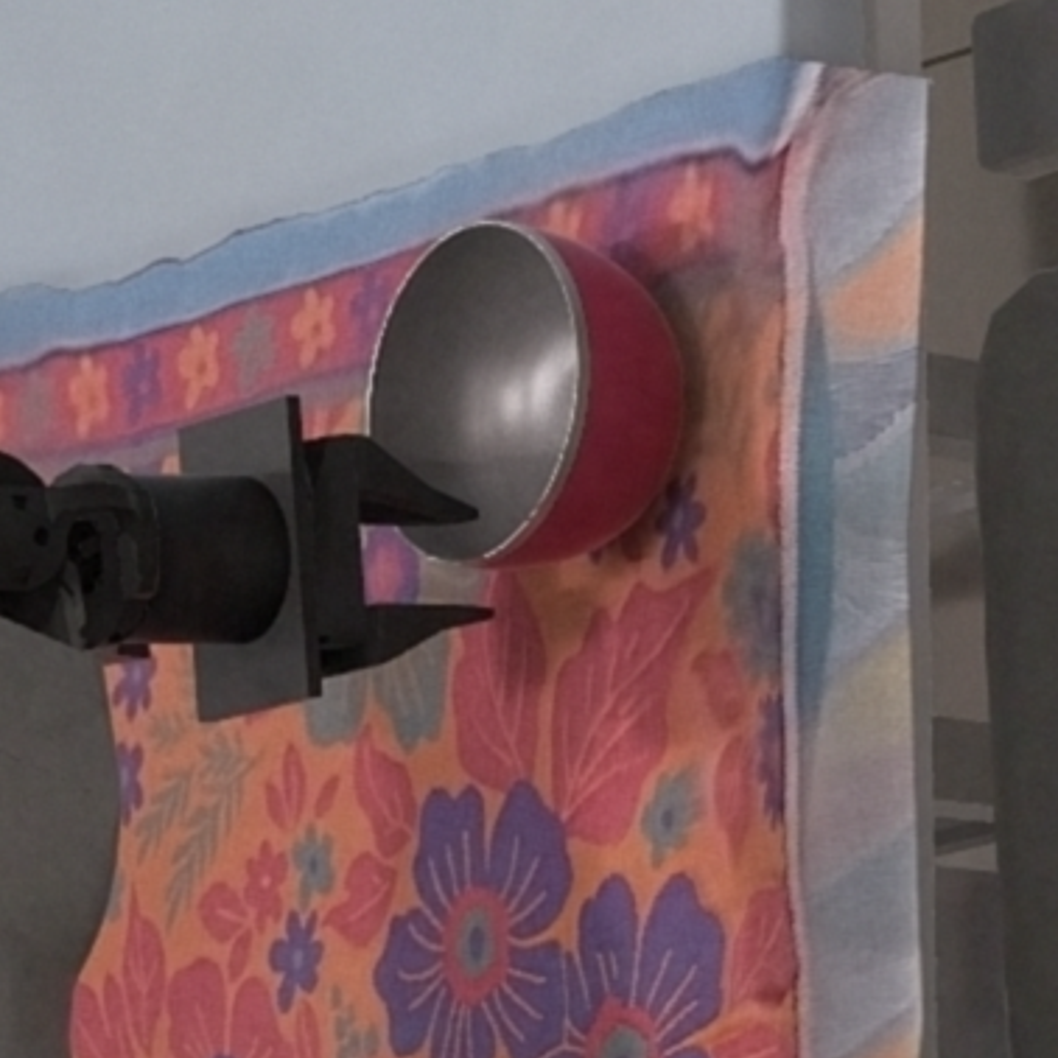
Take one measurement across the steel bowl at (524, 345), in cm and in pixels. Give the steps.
Actual size ≈ 12.0 cm
Edge pixels: (524, 224), (524, 567)
Apparent size = 567 - 224 = 343 px
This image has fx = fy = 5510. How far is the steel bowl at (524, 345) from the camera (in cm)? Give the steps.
Distance = focal length * actual size / apparent size = 5510 * 12.0 / 343 = 192.8 cm
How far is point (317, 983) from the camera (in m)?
2.067
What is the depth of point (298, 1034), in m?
2.071
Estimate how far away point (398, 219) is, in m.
2.111
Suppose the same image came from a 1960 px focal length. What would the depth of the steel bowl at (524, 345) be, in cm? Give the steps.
Distance = focal length * actual size / apparent size = 1960 * 12.0 / 343 = 68.6 cm
